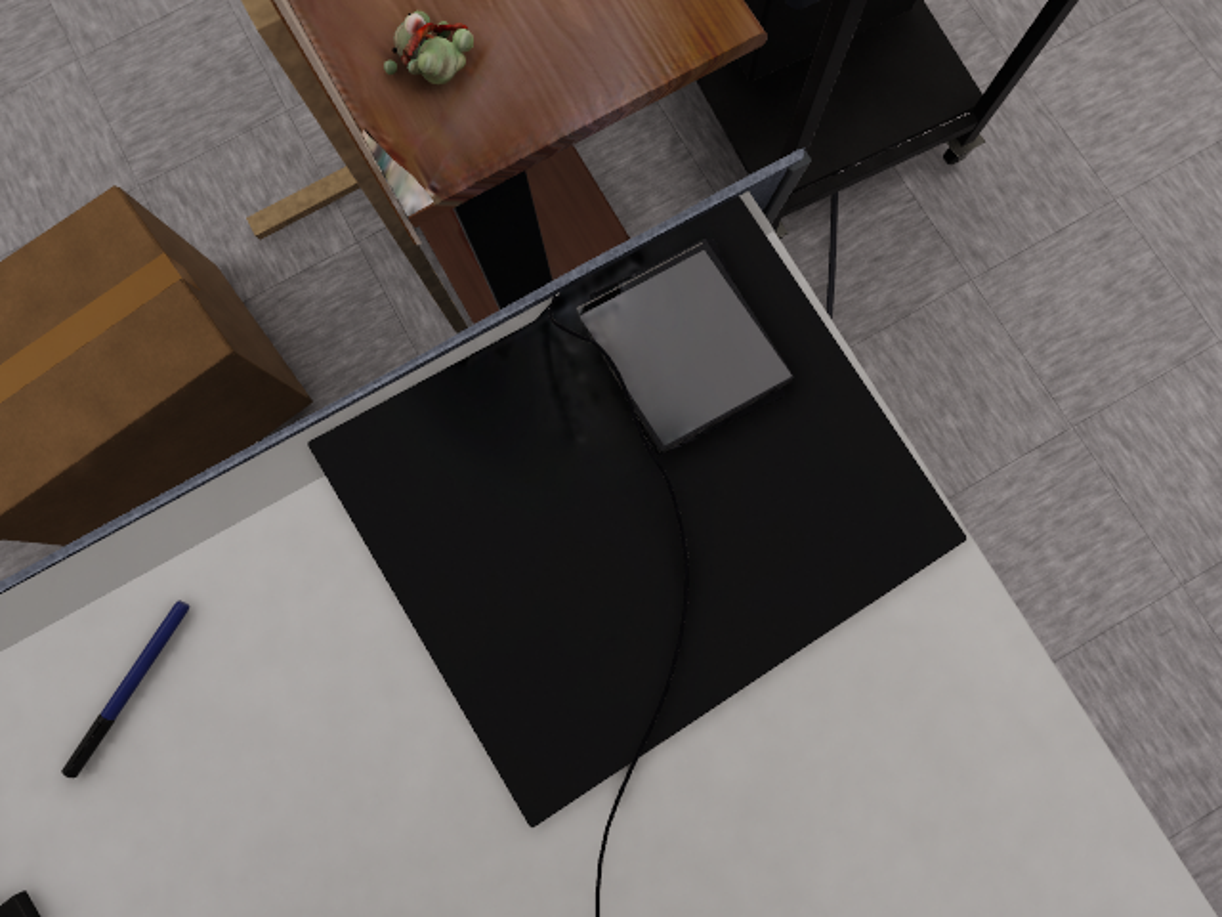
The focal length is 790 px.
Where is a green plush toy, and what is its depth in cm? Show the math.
Position in the image: (411, 37)
Opposite edges: (395, 30), (465, 61)
Size in the image = sqrt((465 - 395)**2 + (61 - 30)**2) = 77 px
Real size ~ 6.0 cm
Depth = focal length * real size / size in the image = 790 * 6.0 / 77 = 61.6 cm
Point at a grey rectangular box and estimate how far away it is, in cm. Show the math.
Position in the image: (682, 356)
Opposite edges: (643, 269), (729, 424)
Size in the image = sqrt((729 - 643)**2 + (424 - 269)**2) = 177 px
Real size ~ 13.6 cm
Depth = focal length * real size / size in the image = 790 * 13.6 / 177 = 60.7 cm
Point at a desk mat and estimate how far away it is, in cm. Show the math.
Position in the image: (583, 568)
Opposite edges: (438, 372), (647, 731)
Size in the image = sqrt((647 - 438)**2 + (731 - 372)**2) = 415 px
Real size ~ 31.0 cm
Depth = focal length * real size / size in the image = 790 * 31.0 / 415 = 59.0 cm
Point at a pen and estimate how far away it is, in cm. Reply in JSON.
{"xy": [119, 696], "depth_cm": 57.1}
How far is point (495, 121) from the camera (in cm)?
66.5
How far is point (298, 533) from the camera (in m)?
0.600
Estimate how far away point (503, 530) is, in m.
0.593
